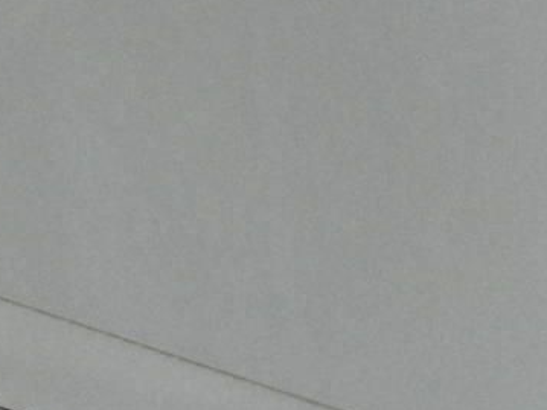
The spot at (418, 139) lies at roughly 27.9 cm from the camera.
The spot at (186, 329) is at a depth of 31.7 cm.
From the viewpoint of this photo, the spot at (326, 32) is 27.6 cm away.
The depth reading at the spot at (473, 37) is 26.7 cm.
